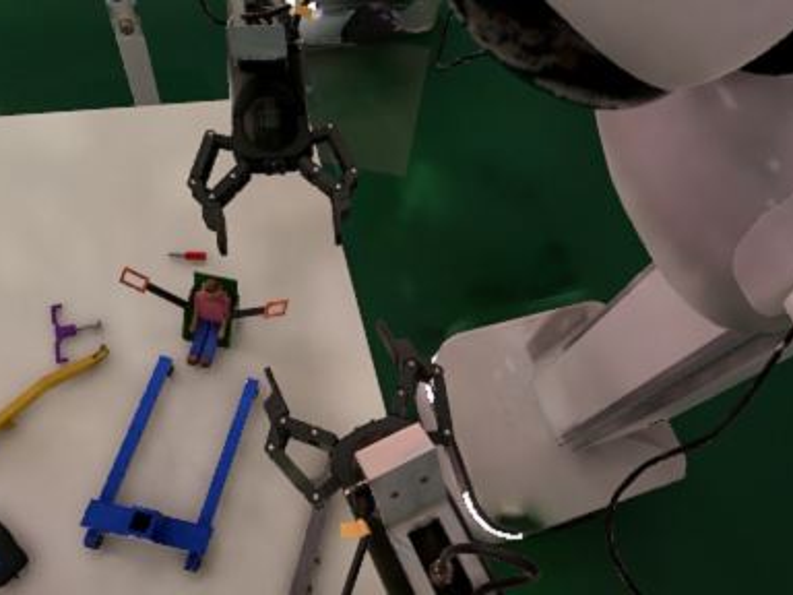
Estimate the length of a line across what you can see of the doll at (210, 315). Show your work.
Physical size ≈ 12.4 cm
Edge pixels: (203, 367), (216, 281)
Size in pixels = √((216 - 203)² + (367 - 281)²) = 87 px
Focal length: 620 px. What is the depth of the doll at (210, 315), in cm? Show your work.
Depth = focal length · physical size / size in pixels = 620 · 12.4 / 87 = 88.4 cm
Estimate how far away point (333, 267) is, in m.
1.008
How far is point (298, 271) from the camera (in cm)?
99.3
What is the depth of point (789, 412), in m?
1.920
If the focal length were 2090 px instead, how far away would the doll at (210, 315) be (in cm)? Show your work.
Depth = focal length · physical size / size in pixels = 2090 · 12.4 / 87 = 297.9 cm
